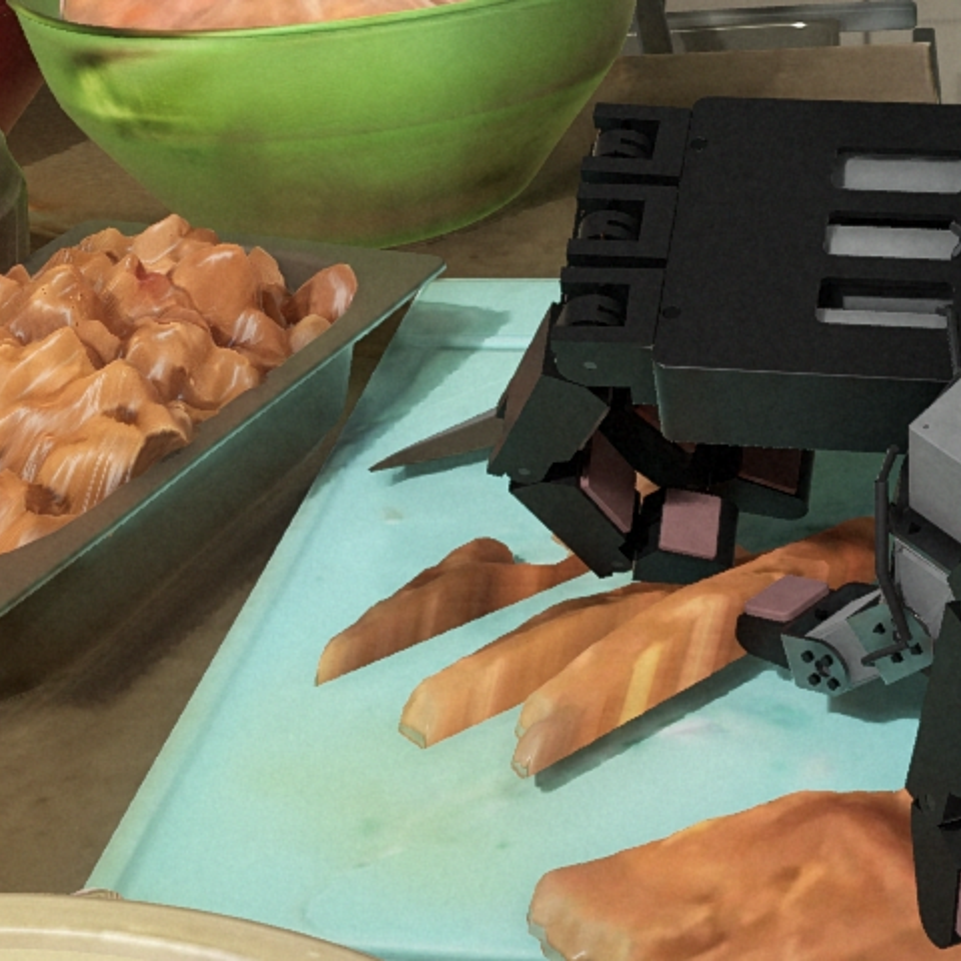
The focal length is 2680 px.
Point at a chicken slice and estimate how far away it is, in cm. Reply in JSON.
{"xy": [625, 689], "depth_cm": 83.2}
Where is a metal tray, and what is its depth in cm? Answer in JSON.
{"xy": [225, 473], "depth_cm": 99.9}
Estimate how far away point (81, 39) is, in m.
1.206
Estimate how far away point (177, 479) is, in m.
0.934
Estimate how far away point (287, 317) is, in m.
1.094
